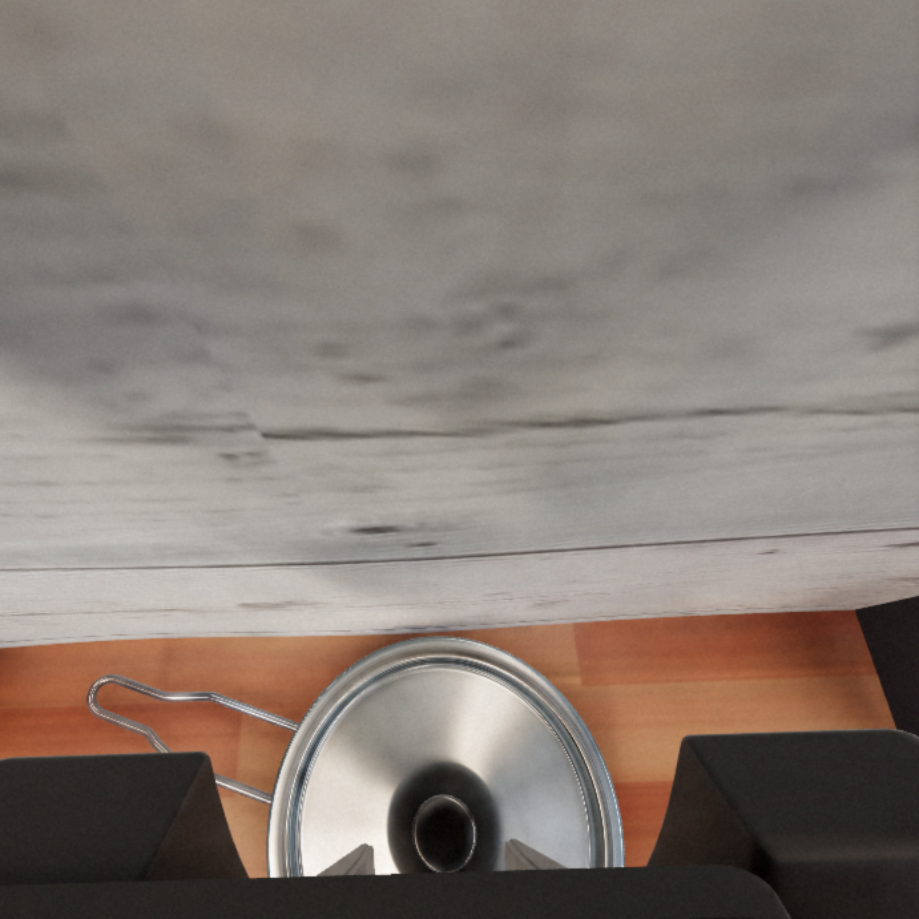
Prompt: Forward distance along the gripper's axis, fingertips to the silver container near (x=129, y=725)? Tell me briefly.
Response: I'd say 4.1 centimetres.

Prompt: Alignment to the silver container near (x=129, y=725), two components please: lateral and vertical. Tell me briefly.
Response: 9.1 centimetres left and 0.0 centimetres up.

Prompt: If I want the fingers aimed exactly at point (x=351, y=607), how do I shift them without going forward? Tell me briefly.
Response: The offset is 2.2 centimetres left and 4.9 centimetres up.

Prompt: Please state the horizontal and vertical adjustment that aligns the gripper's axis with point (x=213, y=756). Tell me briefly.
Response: Move 7.2 centimetres left and 2.4 centimetres down.

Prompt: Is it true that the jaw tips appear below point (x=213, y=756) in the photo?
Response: Yes.

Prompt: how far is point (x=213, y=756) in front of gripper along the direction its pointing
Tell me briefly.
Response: Still 5.5 centimetres.

